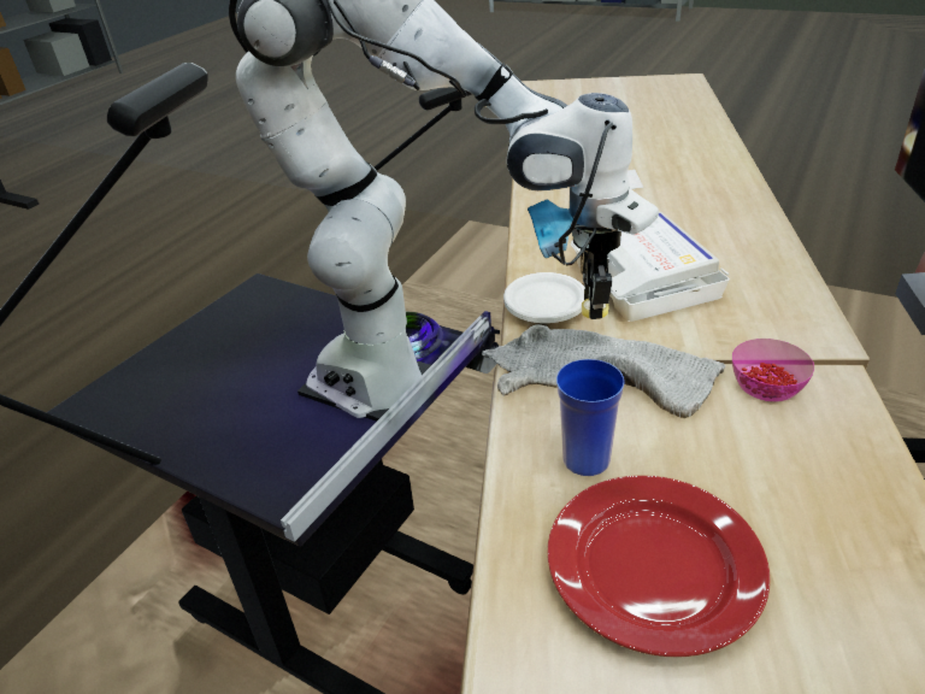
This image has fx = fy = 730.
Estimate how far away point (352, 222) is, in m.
1.089
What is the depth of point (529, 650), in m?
0.816
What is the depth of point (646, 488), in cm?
96.6
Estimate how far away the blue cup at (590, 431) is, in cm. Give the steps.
True span ≈ 16.4 cm
Edge pixels: (590, 359), (590, 475)
Span in pixels = 475 - 359 = 116 px
Distance = focal length · true span / span in pixels = 730 · 16.4 / 116 = 103.2 cm
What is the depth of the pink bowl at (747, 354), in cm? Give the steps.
True span ≈ 12.3 cm
Edge pixels: (733, 369), (813, 369)
Span in pixels = 813 - 733 = 80 px
Distance = focal length · true span / span in pixels = 730 · 12.3 / 80 = 112.2 cm
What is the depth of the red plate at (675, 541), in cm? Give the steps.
True span ≈ 25.7 cm
Edge pixels: (551, 530), (767, 602)
Span in pixels = √((767 - 551)² + (602 - 530)²) = 228 px
Distance = focal length · true span / span in pixels = 730 · 25.7 / 228 = 82.3 cm
